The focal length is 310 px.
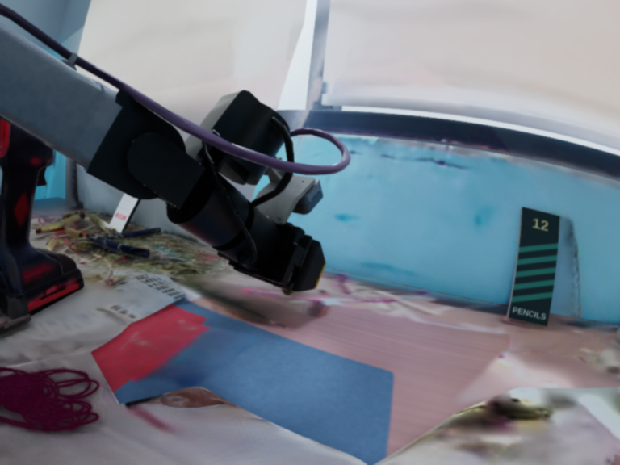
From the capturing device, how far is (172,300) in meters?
0.33

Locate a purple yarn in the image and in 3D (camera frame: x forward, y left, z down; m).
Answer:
(34, 405), at (0.126, 0.183, 0.115)

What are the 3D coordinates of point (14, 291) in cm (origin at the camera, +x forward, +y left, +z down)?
(22.2, 31.3, 6.3)

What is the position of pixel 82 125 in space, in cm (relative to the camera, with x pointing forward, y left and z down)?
(15.2, 14.3, -6.7)

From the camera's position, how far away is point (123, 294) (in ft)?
1.08

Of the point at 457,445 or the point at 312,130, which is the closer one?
the point at 457,445

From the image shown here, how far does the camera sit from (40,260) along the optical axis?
0.844 feet

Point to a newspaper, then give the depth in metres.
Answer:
[79, 327], 0.244 metres

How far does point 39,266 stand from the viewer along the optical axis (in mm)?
254

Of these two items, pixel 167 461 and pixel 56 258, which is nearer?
pixel 167 461

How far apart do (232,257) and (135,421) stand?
0.17 metres

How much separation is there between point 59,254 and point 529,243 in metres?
0.62

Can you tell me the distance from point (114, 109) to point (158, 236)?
464mm

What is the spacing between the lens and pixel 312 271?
1.122ft

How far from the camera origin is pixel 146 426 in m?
0.16

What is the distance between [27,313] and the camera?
0.740ft

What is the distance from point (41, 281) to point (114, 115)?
0.776 feet

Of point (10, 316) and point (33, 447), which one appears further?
point (10, 316)

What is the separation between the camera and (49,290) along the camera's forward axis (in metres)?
0.26
